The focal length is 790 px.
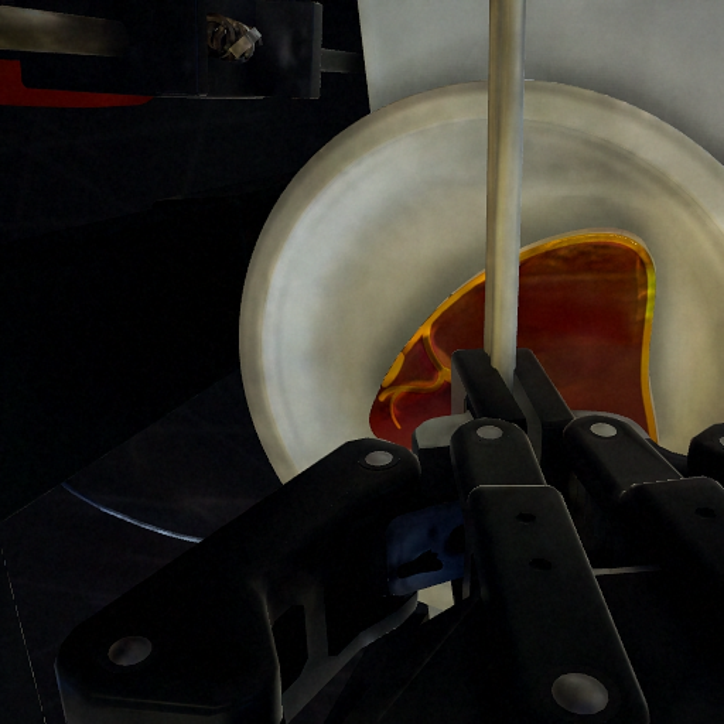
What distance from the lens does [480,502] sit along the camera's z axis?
0.320ft

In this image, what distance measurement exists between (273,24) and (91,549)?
1.351m

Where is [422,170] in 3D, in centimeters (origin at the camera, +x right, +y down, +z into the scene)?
(1.6, -5.1, 21.0)

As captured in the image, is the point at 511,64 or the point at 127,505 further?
the point at 127,505

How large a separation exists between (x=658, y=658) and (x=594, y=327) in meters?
0.126

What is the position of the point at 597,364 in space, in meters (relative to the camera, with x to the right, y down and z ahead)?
(0.060, 0.001, 0.201)

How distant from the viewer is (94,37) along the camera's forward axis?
4.61 inches

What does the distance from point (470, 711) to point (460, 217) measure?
0.518 feet

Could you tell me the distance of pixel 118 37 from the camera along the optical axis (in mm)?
122

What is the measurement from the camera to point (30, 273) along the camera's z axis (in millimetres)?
242

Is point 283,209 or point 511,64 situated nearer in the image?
point 511,64

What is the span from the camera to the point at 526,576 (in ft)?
0.275

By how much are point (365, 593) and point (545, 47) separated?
5.69 inches

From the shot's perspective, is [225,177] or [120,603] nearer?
[120,603]

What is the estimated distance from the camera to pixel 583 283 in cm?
19.6

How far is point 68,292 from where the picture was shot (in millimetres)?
257

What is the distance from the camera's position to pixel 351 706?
0.253 meters

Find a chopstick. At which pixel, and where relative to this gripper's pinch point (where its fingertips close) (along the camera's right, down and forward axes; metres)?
(505,347), offset (0.000, -0.008, -0.019)
